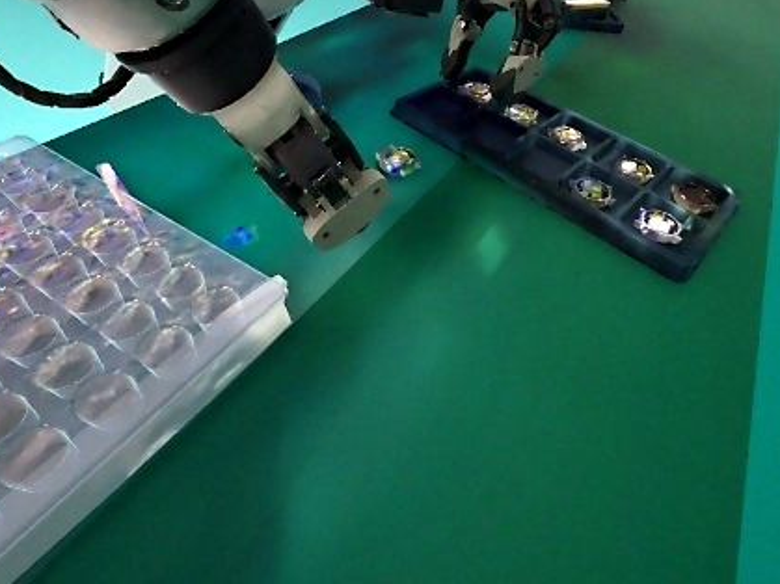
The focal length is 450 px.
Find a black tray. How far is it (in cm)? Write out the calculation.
Location: (524, 160)
Edges: (415, 91), (716, 241)
Apparent size = sqrt((716 - 415)^2 + (241 - 91)^2) = 336 px
True size ≈ 35.3 cm
Depth = focal length * true size / apparent size = 450 * 35.3 / 336 = 47.3 cm
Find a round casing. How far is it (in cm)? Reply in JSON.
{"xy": [693, 194], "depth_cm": 44.6}
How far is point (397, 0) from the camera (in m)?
0.22
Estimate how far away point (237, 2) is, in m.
0.17
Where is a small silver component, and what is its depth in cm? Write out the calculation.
Location: (564, 138)
Edges: (550, 128), (586, 146)
Apparent size = sqrt((586 - 550)^2 + (146 - 128)^2) = 40 px
True size ≈ 4.5 cm
Depth = focal length * true size / apparent size = 450 * 4.5 / 40 = 50.6 cm
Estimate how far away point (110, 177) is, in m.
0.39
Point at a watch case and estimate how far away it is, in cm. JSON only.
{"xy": [665, 224], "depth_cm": 41.0}
